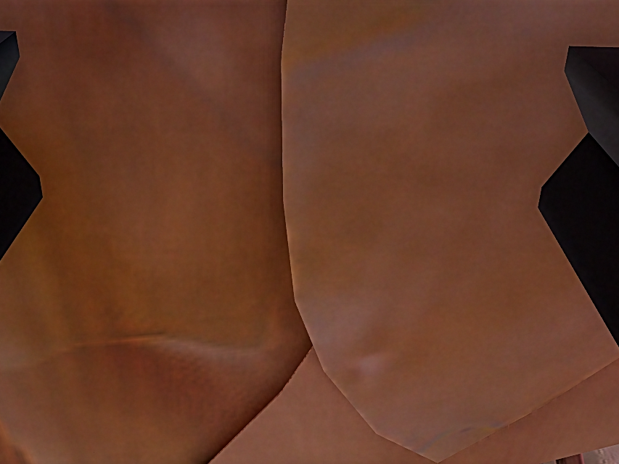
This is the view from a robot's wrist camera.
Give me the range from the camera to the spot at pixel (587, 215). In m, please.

0.085 meters

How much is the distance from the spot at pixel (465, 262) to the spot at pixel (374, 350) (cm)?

3.4 centimeters

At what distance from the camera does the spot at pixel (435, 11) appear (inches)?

4.2 inches

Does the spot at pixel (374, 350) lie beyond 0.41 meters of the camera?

nope

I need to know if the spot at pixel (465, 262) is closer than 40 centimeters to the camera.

yep

